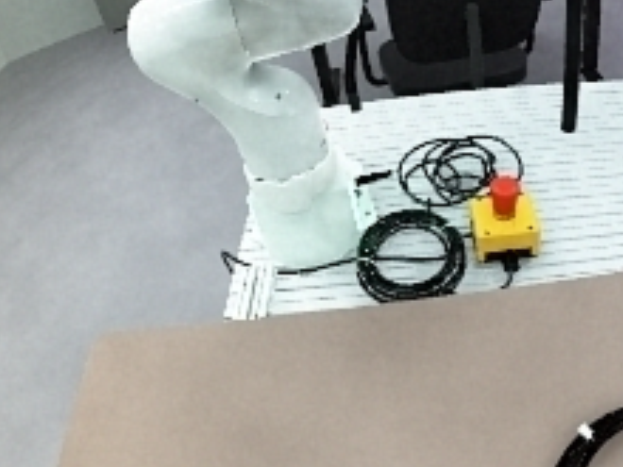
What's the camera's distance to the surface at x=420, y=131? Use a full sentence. The picture puts the surface at x=420, y=131 at a depth of 871 mm.
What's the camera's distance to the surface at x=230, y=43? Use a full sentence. The picture puts the surface at x=230, y=43 at a depth of 502 mm.
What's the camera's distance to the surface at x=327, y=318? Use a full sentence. The picture puts the surface at x=327, y=318 at a depth of 479 mm.
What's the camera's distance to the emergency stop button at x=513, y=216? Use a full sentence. The picture puts the emergency stop button at x=513, y=216 at a depth of 607 mm.
